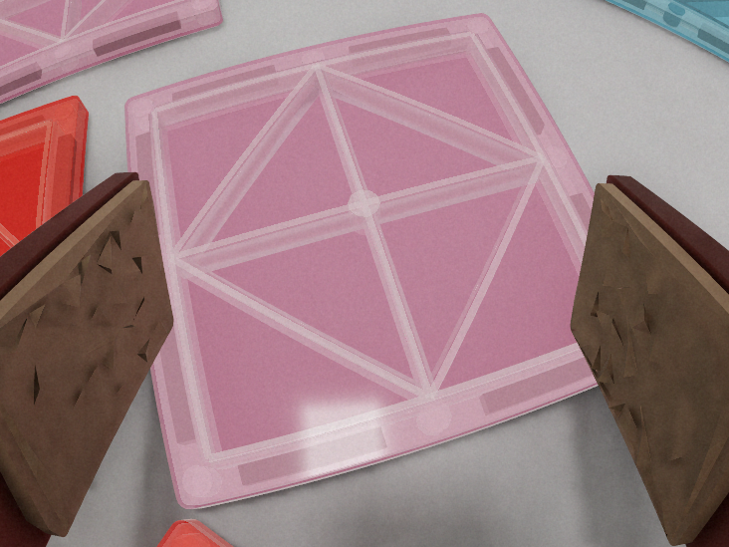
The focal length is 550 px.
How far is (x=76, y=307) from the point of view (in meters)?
0.048

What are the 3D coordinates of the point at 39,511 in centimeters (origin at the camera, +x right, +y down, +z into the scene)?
(-2.9, 2.1, 3.9)

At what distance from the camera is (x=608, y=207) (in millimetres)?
60

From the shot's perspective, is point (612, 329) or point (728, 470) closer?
point (728, 470)

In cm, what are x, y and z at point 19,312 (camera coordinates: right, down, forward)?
(-2.8, 0.3, 3.9)

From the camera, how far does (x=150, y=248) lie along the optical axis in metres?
0.066

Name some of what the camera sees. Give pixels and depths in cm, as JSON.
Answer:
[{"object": "pink square tile", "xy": [98, 13], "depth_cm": 10.6}]

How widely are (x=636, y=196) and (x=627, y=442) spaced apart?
28 millimetres

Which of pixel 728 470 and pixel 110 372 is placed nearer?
pixel 728 470

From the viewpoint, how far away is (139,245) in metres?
0.063

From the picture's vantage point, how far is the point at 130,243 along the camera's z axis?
6.1 centimetres

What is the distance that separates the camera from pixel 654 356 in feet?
0.157

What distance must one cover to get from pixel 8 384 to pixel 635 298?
0.060 metres

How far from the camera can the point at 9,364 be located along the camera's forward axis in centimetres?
3.7

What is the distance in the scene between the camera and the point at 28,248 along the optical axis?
4.6cm
